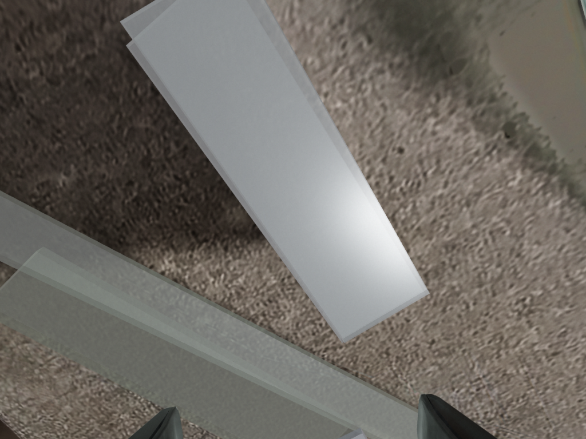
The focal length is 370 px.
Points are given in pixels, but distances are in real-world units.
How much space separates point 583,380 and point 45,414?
264 millimetres

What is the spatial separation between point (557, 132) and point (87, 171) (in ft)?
0.61

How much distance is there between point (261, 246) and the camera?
0.513ft

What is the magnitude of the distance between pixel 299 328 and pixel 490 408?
11.1 cm

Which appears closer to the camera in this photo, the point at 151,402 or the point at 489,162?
the point at 489,162

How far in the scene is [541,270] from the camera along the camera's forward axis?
0.553 feet

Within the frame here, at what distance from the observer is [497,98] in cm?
14.5

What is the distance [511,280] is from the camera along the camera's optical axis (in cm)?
16.9

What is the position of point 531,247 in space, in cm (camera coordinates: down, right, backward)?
(1.3, 10.6, -16.5)

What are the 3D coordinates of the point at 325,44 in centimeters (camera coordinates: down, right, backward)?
(-6.4, 1.2, -13.5)

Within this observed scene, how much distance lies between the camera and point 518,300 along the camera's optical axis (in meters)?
0.17

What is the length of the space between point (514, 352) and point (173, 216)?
173 mm

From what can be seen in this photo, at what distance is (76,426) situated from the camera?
0.18 meters

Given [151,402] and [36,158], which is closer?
[36,158]

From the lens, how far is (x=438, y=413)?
0.249 feet

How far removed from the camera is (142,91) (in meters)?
0.14
